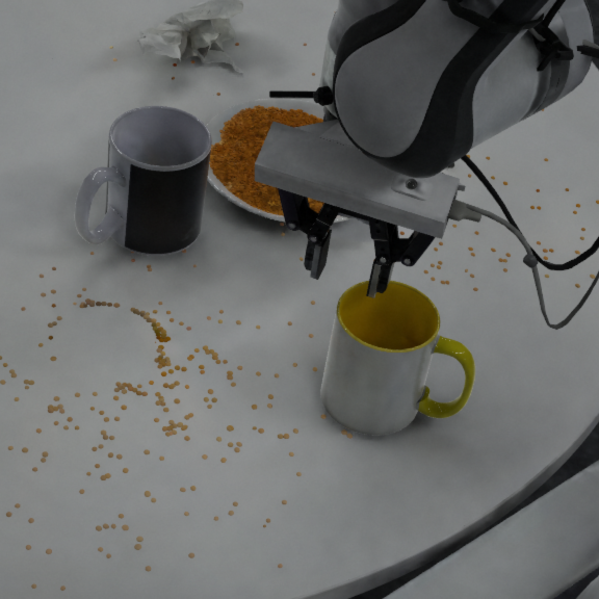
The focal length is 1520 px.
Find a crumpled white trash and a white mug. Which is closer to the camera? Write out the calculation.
Crumpled white trash: at (209, 33), depth: about 155.7 cm
White mug: at (379, 390), depth: about 118.7 cm
Comparison: 118.7 < 155.7
Closer: white mug
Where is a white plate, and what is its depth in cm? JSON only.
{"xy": [316, 111], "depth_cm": 150.9}
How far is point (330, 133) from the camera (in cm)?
101.6
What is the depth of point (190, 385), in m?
1.236
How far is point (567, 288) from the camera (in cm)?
139.3
